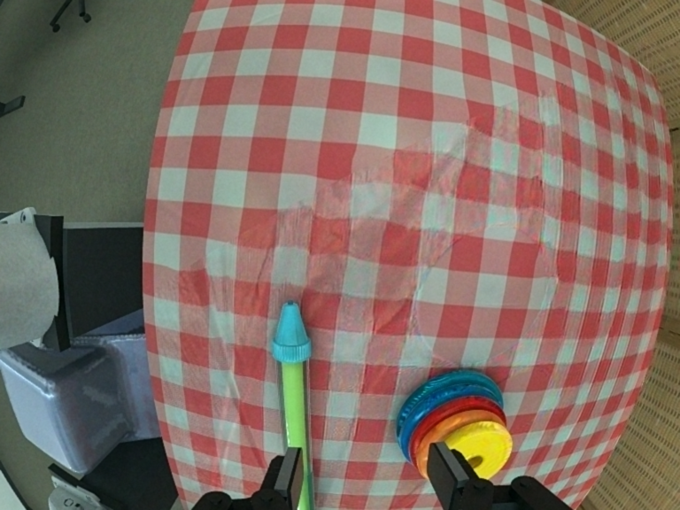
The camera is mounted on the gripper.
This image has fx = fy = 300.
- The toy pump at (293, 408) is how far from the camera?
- Approx. 230 mm
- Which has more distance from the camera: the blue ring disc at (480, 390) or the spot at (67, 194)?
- The spot at (67, 194)
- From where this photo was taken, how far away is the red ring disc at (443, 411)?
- Approx. 219 mm
